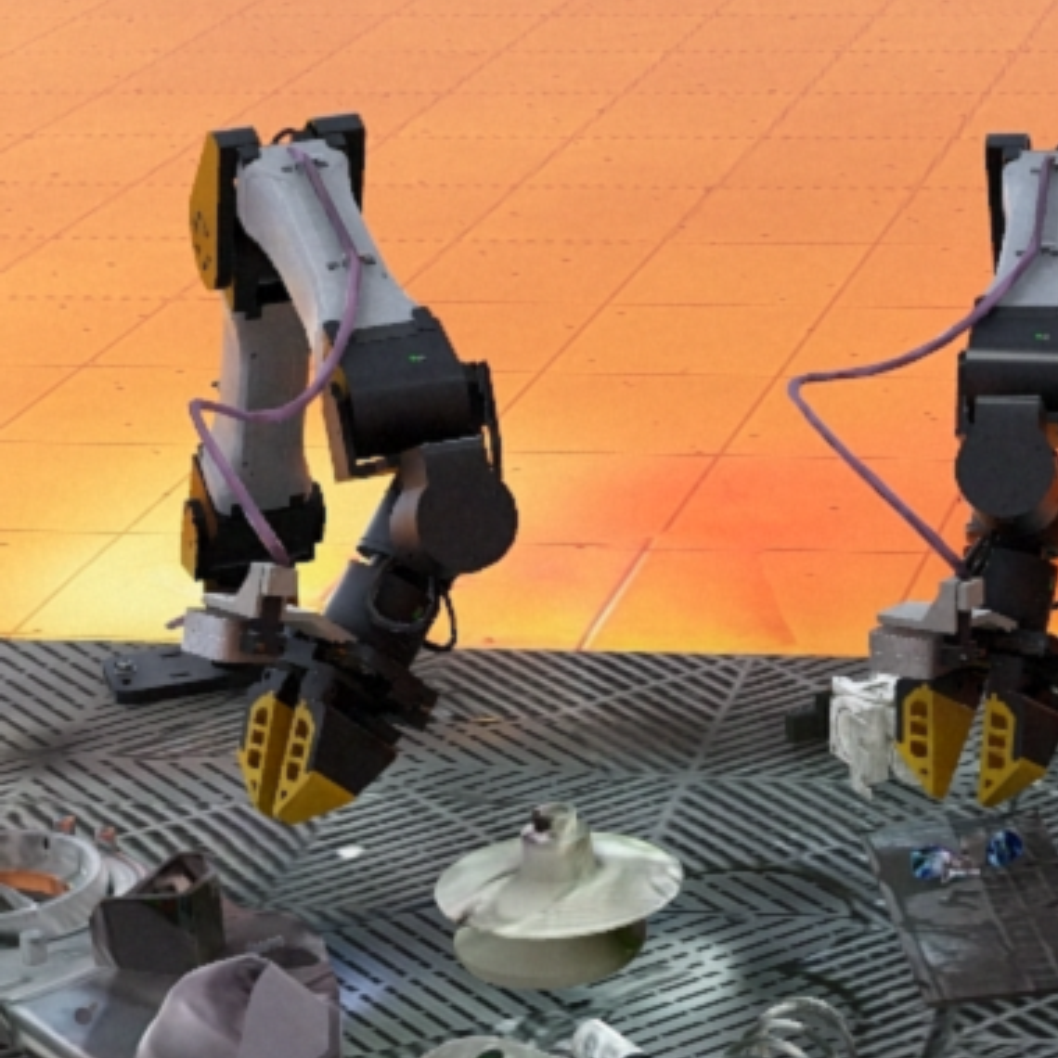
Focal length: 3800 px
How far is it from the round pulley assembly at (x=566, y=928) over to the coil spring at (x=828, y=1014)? 0.18 m
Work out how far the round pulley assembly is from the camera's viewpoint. 2.03 m
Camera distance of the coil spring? 1.92 m
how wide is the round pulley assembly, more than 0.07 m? yes
